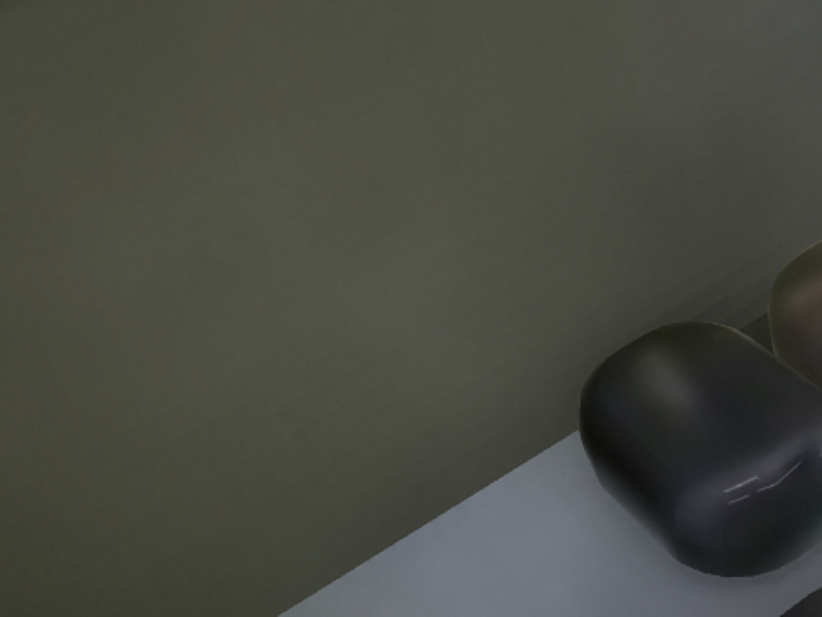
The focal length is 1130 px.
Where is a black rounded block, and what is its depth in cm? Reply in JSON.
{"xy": [712, 483], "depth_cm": 41.3}
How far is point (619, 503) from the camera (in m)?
0.460
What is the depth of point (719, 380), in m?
0.452
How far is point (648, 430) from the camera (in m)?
0.438
